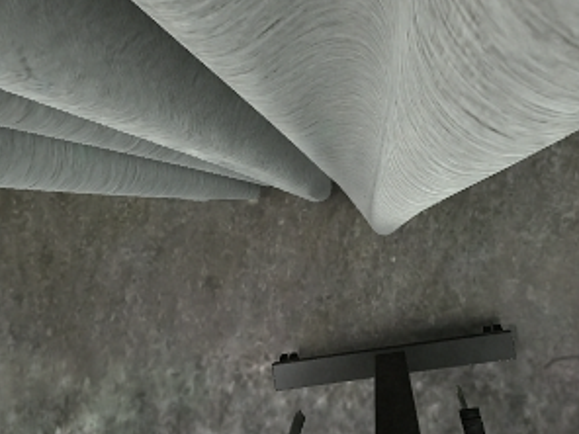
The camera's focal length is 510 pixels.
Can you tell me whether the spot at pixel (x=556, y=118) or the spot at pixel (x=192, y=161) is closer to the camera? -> The spot at pixel (x=556, y=118)
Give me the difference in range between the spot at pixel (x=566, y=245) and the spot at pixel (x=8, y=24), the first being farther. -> Around 108.0 cm
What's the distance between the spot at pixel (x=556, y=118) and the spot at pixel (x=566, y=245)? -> Around 134.2 cm
